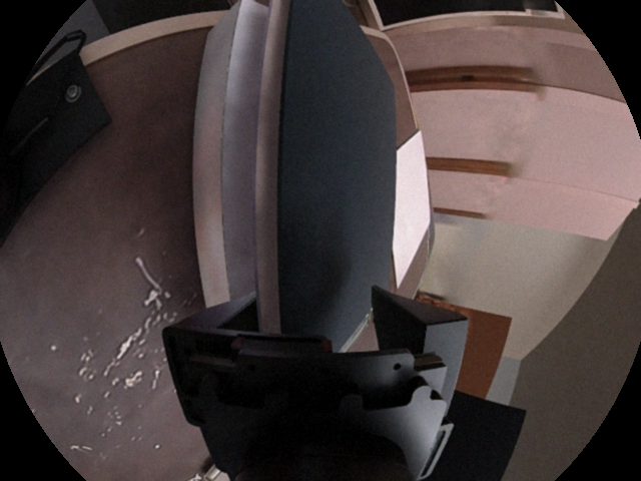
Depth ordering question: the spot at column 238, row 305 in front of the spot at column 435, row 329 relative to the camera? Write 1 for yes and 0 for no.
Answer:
0
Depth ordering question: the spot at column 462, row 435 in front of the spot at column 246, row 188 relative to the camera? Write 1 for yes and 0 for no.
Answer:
0
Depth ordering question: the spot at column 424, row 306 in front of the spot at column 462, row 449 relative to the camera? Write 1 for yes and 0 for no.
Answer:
1
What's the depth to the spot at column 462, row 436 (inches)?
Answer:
~11.5 in
